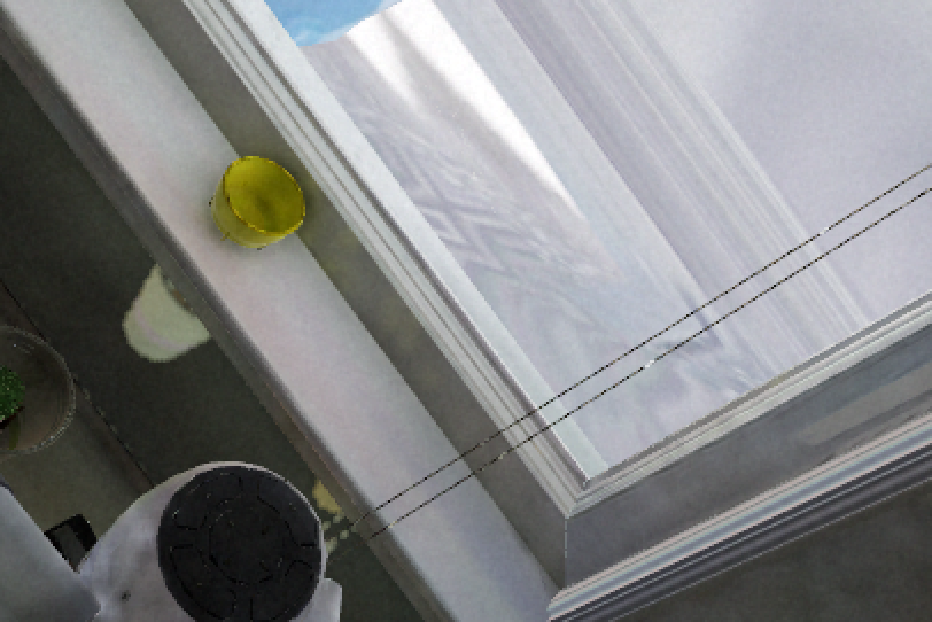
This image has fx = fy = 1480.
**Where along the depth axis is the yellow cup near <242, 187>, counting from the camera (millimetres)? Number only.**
987

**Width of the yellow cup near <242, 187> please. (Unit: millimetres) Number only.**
61

